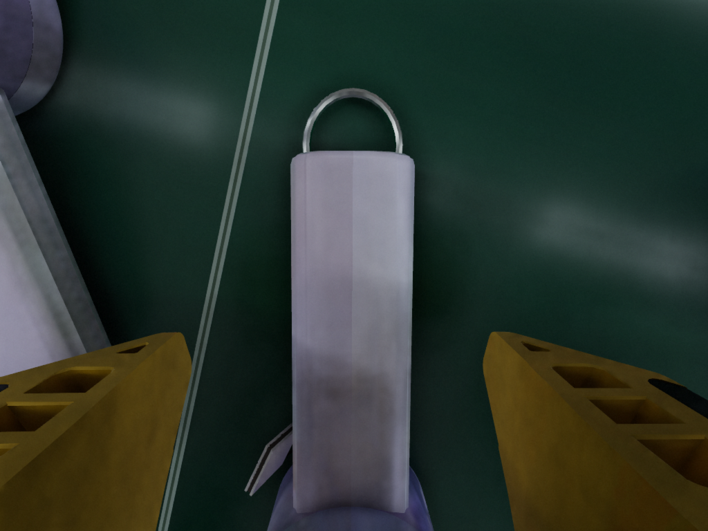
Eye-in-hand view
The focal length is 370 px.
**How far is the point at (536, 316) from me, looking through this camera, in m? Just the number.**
0.146

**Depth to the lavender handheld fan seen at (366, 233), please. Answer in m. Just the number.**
0.109

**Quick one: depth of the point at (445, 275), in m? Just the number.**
0.142

